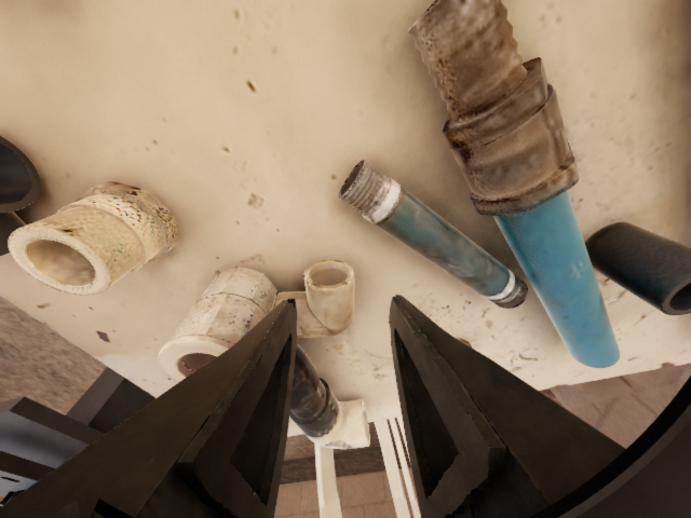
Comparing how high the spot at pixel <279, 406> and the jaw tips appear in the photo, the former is lower.
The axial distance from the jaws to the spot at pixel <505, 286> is 0.023 meters.
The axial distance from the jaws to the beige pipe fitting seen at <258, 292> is 0.026 meters.
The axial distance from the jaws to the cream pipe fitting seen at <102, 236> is 0.009 meters.
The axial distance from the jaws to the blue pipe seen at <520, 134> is 0.009 meters.
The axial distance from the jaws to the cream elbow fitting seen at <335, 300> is 0.015 meters.
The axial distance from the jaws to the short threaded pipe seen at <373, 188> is 0.024 meters.
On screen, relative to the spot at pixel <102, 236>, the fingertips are lower.
